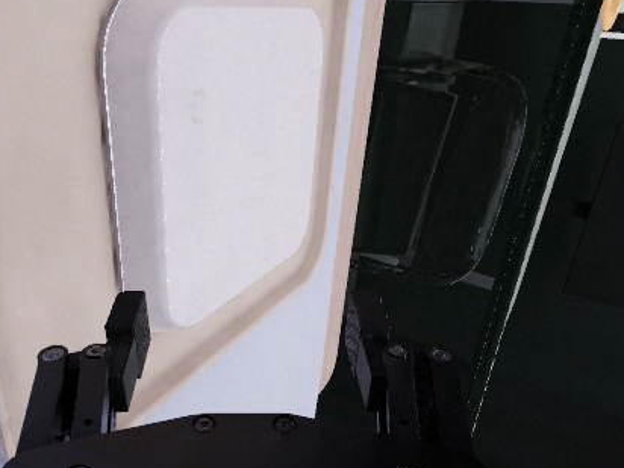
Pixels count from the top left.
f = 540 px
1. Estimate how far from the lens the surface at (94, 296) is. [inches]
8.2 inches
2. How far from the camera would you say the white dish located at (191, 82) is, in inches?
8.0 inches
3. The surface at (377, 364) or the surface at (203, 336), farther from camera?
The surface at (203, 336)
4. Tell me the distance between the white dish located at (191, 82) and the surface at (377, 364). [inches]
5.0 inches
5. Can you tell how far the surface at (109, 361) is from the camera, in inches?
5.0 inches
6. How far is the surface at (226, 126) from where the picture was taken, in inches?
9.1 inches
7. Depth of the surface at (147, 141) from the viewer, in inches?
7.7 inches
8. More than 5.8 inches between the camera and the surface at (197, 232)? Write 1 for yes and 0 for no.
1
